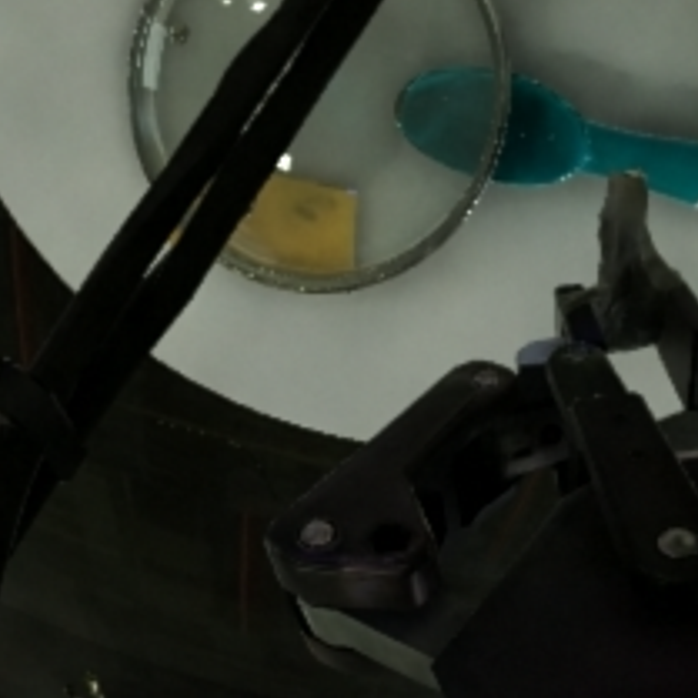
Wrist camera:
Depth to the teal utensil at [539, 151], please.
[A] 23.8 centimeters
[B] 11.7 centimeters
A
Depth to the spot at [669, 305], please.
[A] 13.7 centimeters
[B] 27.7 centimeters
A
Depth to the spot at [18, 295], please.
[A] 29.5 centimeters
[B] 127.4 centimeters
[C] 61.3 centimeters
B
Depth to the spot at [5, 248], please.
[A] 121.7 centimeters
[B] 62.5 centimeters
A
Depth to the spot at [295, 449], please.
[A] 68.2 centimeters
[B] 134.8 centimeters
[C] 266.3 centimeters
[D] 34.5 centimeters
B
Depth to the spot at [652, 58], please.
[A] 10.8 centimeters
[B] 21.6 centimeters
B
